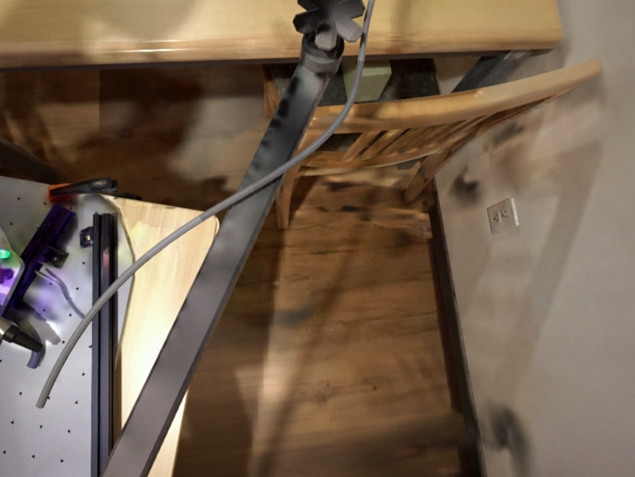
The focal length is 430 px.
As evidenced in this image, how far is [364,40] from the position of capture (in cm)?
26.9

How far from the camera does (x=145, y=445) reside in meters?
0.23

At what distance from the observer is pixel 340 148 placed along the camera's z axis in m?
1.03

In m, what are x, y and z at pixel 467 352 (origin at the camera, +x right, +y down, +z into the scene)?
(0.461, 0.350, 1.358)

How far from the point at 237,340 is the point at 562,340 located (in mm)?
894

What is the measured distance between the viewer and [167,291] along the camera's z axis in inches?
26.53

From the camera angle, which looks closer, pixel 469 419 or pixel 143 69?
pixel 469 419

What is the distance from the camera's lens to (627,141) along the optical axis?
0.71 meters

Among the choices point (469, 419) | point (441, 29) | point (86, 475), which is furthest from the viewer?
point (469, 419)

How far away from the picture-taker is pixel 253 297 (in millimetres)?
1397

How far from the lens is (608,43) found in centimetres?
73.0

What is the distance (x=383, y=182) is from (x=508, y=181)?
0.53 meters

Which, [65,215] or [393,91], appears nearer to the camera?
[65,215]

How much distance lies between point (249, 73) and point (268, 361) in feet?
3.24

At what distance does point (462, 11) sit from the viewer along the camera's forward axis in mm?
773

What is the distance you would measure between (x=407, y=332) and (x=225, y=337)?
589mm

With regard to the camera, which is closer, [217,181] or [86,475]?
[86,475]

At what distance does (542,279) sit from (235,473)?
40.21 inches

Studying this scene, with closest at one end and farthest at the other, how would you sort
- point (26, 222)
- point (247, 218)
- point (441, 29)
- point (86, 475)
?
point (247, 218), point (86, 475), point (26, 222), point (441, 29)

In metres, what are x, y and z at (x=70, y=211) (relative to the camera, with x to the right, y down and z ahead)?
(-0.375, -0.042, 0.646)

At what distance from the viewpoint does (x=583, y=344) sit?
2.823ft

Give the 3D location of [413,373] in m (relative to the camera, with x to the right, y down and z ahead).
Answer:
(0.310, 0.438, 1.418)

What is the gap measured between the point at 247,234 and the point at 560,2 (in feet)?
2.83
